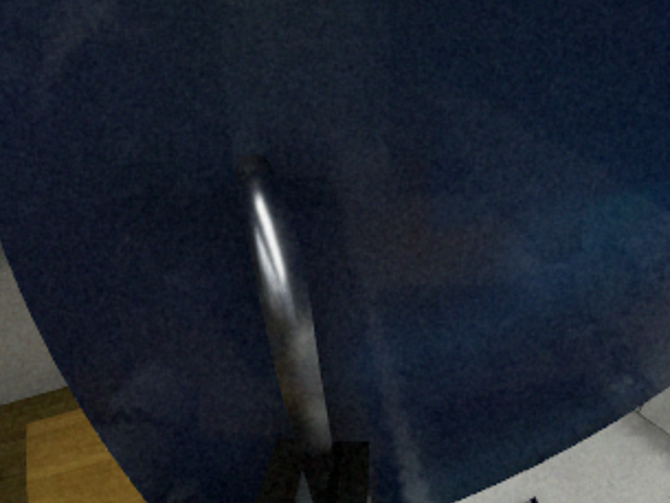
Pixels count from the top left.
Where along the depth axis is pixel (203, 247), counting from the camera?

80 mm.

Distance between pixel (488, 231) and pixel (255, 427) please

74 mm.

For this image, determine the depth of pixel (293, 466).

76 mm.

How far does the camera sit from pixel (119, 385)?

89 mm.

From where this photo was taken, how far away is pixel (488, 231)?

97 mm.

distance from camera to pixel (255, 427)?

106 mm.

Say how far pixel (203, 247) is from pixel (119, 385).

40 mm.

